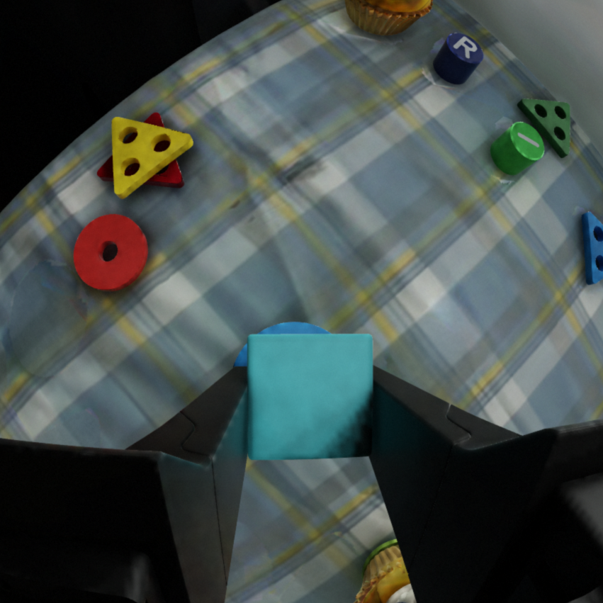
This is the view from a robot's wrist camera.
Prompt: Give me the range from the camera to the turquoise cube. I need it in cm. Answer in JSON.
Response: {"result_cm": 9.5}

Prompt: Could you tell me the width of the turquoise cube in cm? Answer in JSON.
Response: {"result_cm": 3.0}

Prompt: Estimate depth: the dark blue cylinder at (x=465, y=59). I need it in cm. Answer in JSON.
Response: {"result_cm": 21.1}

